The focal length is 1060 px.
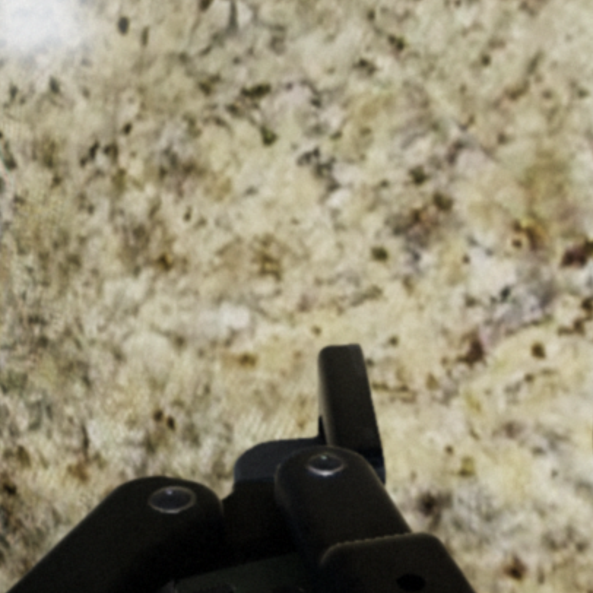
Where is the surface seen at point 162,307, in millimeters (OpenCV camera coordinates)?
(-42, 3, 333)

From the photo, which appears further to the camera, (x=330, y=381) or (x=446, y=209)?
(x=446, y=209)

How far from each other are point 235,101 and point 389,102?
0.052 metres

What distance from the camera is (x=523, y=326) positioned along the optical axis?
0.263m

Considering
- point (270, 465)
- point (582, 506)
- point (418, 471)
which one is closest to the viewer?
point (270, 465)

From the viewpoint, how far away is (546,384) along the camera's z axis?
0.260 metres

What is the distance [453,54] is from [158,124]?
102 millimetres

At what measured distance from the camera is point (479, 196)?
26.7 centimetres

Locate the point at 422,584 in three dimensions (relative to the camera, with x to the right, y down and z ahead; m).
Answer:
(0.011, 0.026, 0.095)

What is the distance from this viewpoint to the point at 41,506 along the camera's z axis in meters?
0.375

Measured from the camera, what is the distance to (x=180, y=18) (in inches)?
12.58

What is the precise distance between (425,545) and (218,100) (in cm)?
23.1

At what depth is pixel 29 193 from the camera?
0.366 metres

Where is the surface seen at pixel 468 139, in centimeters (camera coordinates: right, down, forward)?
(4.3, -3.9, 26.8)

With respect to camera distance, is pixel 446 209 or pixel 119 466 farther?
pixel 119 466

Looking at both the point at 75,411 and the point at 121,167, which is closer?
the point at 121,167

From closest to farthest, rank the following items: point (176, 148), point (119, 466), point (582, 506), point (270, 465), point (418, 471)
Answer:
1. point (270, 465)
2. point (582, 506)
3. point (418, 471)
4. point (176, 148)
5. point (119, 466)

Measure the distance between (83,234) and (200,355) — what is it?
2.46 inches

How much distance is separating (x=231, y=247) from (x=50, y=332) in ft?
0.286

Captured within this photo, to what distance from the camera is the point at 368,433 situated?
0.451ft

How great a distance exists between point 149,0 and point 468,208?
0.413 feet

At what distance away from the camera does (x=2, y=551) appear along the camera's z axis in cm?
39.1

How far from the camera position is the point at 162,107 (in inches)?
12.86
